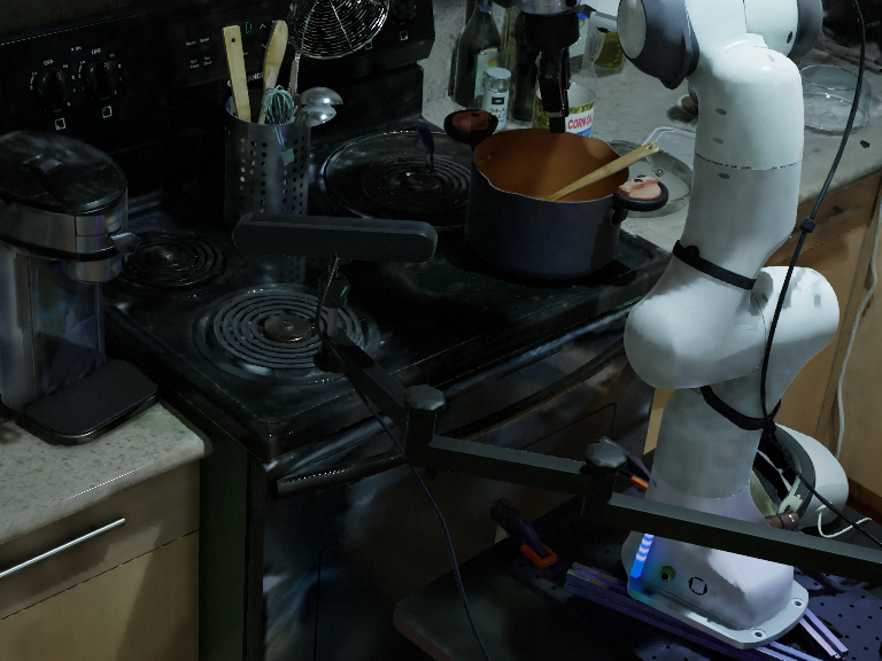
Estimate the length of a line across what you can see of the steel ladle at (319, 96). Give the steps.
True size: about 5.7 cm
Edges: (297, 100), (338, 94)
Size in the image = sqrt((338 - 297)^2 + (100 - 94)^2) = 41 px
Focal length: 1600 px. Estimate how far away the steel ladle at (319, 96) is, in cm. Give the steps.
Depth = focal length * true size / size in the image = 1600 * 5.7 / 41 = 222.4 cm
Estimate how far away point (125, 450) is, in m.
1.917
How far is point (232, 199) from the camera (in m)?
2.277
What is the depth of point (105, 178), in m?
1.830
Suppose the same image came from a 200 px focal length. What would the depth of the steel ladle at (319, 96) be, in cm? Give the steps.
Depth = focal length * true size / size in the image = 200 * 5.7 / 41 = 27.8 cm
